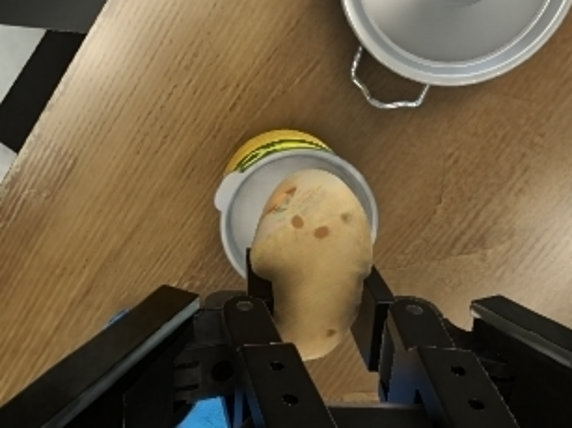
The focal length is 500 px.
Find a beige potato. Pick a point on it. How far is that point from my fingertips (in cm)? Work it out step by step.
Where the fingertips would meet: at (302, 272), depth ~ 16.8 cm
Beige potato: at (310, 242), depth ~ 13.5 cm
Forward = object depth - fingertip depth = 13.5 - 16.8 = -3.3 cm
Right of the fingertips ~ -0.4 cm
Down from the fingertips ~ -1.4 cm
Total distance = sqrt(forward**2 + right**2 + down**2) = sqrt((-3.3)**2 + (-0.4)**2 + (-1.4)**2) = 3.6 cm
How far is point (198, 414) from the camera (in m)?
0.276
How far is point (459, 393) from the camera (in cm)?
8.5
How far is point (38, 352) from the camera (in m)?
0.285
